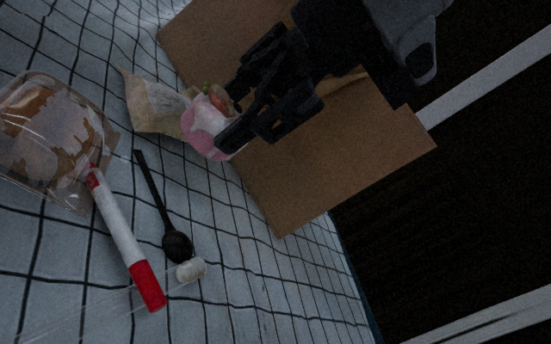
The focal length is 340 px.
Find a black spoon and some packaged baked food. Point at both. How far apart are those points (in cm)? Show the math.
Black spoon: at (176, 246), depth ≈ 33.5 cm
Packaged baked food: at (45, 115), depth ≈ 25.1 cm
Difference in the image plane ≈ 13.5 cm
Depth difference = 33.5 − 25.1 = 8.4 cm
Total distance = √(difference in the image plane² + depth difference²) = √(13.5² + 8.4²) = 15.9 cm
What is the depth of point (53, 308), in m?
0.23
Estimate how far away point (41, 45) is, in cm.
36.0
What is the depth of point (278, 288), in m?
0.45
